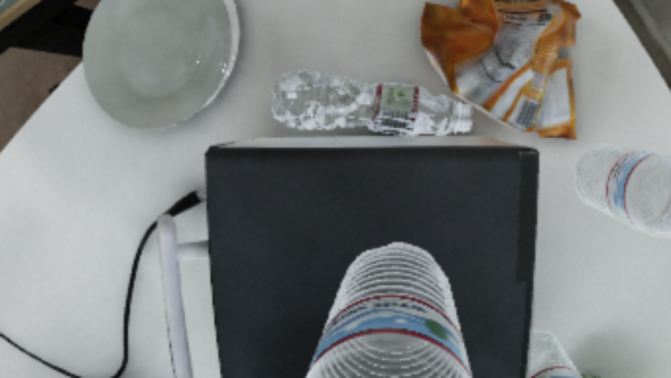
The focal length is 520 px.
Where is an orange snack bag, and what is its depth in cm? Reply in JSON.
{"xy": [488, 38], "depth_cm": 42.9}
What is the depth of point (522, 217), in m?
0.30
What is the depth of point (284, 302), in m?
0.31
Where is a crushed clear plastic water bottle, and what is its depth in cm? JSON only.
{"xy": [325, 93], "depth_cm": 44.6}
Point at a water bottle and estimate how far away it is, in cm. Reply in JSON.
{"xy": [638, 182], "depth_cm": 35.4}
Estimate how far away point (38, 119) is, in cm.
50.0
